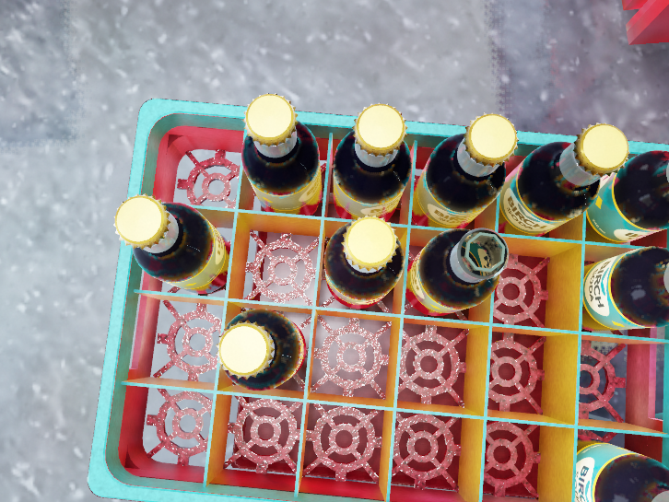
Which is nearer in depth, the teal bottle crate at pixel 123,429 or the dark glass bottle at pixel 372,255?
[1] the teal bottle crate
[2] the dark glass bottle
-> [2] the dark glass bottle
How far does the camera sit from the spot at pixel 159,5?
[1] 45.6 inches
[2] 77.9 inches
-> [1] 45.6 inches
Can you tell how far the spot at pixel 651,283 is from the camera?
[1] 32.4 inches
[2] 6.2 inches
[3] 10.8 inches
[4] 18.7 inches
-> [4] 18.7 inches
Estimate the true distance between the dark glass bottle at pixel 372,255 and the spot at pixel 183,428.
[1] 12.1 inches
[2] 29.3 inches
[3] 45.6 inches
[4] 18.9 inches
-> [2] 29.3 inches
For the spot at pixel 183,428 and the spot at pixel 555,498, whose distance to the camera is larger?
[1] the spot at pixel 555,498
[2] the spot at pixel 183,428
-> [2] the spot at pixel 183,428
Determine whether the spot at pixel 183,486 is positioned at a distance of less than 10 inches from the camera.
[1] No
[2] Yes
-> [1] No
